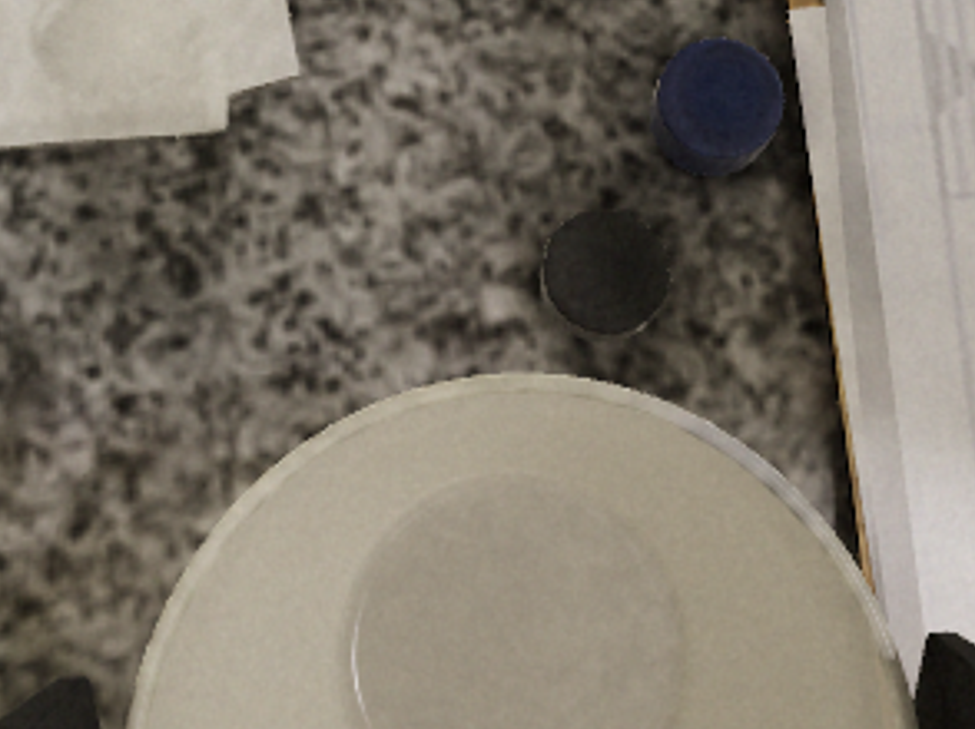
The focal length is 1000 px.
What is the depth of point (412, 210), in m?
0.207
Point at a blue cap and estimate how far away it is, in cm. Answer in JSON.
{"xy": [694, 127], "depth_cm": 19.8}
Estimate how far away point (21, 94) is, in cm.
20.5
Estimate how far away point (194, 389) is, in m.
0.197
